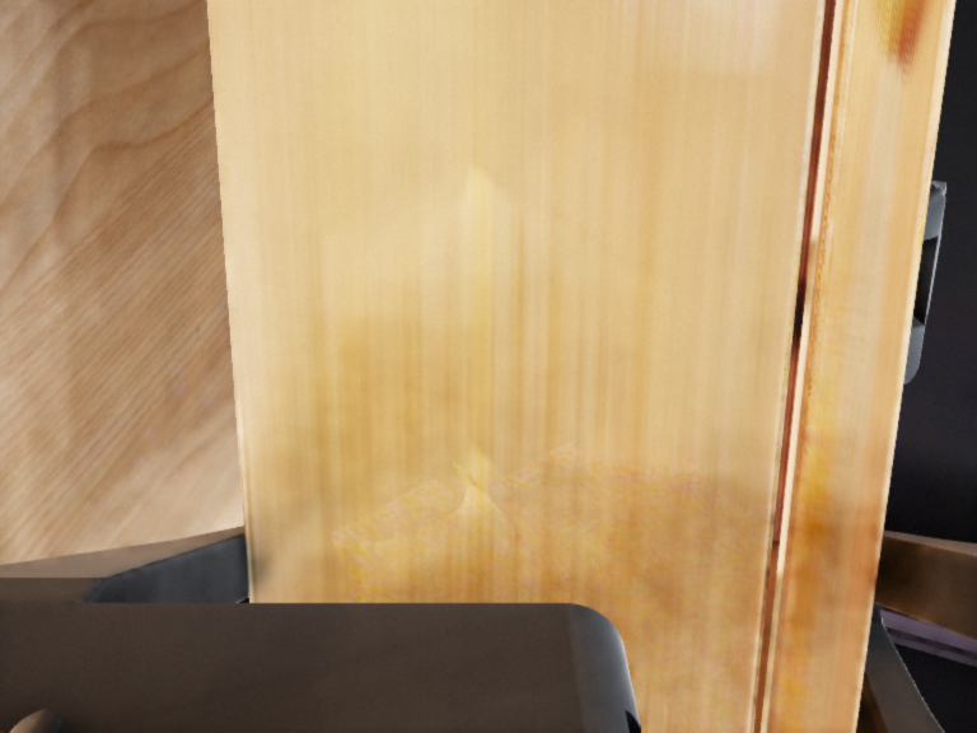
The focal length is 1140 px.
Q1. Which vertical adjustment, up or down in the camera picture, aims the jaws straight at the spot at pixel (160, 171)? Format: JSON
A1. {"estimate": "up"}

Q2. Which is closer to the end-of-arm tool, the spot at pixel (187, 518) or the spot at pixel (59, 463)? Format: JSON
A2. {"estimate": "spot at pixel (59, 463)"}

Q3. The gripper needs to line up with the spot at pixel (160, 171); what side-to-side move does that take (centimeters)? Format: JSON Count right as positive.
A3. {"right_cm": -8.2}

